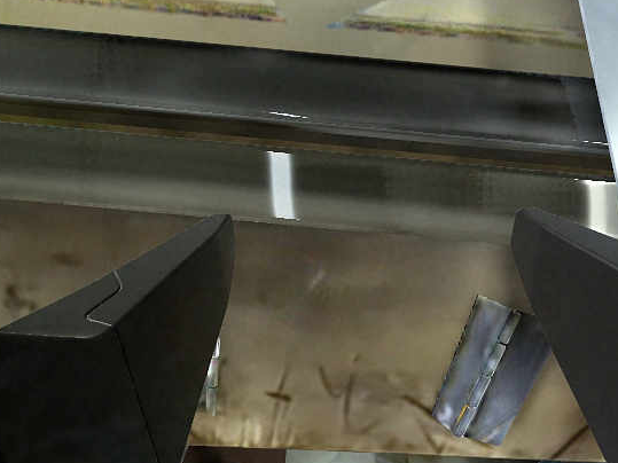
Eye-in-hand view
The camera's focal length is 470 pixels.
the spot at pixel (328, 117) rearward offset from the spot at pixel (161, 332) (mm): 70
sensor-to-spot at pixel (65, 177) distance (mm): 142
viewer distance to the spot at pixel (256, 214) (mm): 141
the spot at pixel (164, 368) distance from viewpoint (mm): 75
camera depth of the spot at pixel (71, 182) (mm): 142
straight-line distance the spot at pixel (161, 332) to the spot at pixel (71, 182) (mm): 90
